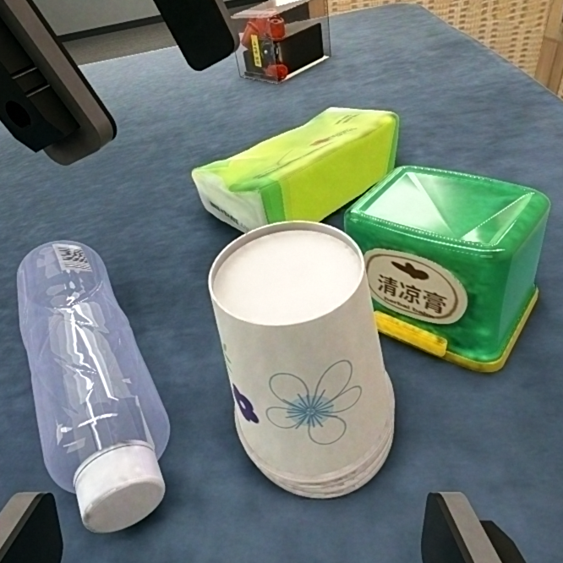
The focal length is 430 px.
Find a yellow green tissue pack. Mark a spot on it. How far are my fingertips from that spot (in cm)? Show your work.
Where the fingertips would meet: pixel (242, 500), depth ≈ 10.5 cm
Yellow green tissue pack: pixel (345, 169), depth ≈ 31.7 cm
Forward = object depth - fingertip depth = 31.7 - 10.5 = 21.2 cm
Right of the fingertips ≈ 6.1 cm
Down from the fingertips ≈ -13.3 cm
Straight-line distance = sqrt(forward^2 + right^2 + down^2) = sqrt(21.2^2 + 6.1^2 + (-13.3)^2) = 25.8 cm
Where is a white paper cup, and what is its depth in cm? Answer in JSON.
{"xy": [349, 484], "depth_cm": 17.8}
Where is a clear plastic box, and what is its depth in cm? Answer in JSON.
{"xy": [276, 30], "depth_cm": 54.7}
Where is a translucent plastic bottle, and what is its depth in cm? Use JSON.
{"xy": [57, 334], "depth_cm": 21.0}
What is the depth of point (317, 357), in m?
0.134
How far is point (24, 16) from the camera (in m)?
0.090
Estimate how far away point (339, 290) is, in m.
0.138
